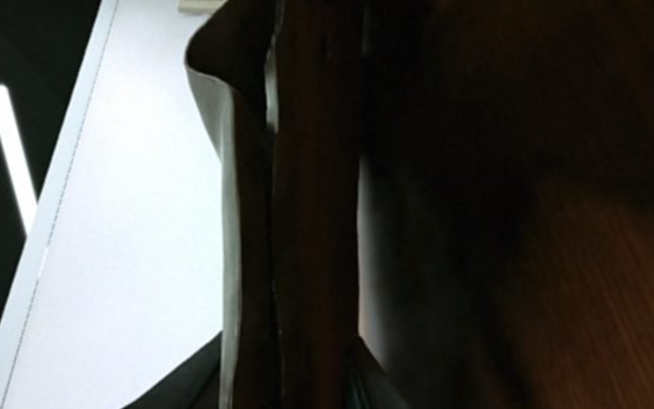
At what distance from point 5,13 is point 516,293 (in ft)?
3.17

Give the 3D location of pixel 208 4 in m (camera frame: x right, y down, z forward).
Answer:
(-0.210, -0.353, 0.618)

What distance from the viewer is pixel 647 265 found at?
7.0cm

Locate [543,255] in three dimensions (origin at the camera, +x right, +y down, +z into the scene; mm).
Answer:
(59, 14, 98)

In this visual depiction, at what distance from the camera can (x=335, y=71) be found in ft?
0.80

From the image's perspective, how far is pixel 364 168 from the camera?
316 mm

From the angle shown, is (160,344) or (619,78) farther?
(160,344)

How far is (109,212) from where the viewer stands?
44.4 centimetres

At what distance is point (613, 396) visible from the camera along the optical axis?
77mm

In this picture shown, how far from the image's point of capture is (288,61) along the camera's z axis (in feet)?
0.30

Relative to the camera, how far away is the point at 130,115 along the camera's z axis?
0.52 meters

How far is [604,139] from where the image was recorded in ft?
0.26

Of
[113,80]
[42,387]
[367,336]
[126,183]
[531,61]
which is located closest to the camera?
[531,61]

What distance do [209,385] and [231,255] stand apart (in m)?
0.03

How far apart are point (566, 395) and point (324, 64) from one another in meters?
0.19

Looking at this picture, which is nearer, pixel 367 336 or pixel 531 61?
pixel 531 61

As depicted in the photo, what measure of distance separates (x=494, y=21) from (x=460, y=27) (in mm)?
24

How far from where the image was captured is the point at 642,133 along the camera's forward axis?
70mm

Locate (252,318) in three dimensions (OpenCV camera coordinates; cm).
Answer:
(-1.4, 2.1, 6.3)

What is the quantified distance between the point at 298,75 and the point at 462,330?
11.7 cm

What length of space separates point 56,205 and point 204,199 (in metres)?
0.18

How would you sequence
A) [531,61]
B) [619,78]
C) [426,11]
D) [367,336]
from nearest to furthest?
[619,78] → [531,61] → [426,11] → [367,336]
